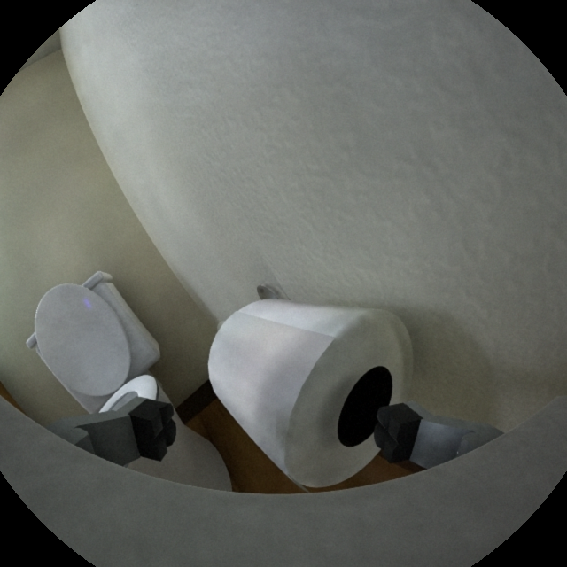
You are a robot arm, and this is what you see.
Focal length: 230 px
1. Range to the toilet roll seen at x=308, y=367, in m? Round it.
0.08
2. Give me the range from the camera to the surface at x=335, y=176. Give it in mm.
115
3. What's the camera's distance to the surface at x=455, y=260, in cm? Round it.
9
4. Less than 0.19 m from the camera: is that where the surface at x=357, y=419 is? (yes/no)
Yes
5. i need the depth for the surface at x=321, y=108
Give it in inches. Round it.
4
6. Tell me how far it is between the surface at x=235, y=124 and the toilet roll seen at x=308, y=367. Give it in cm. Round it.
16
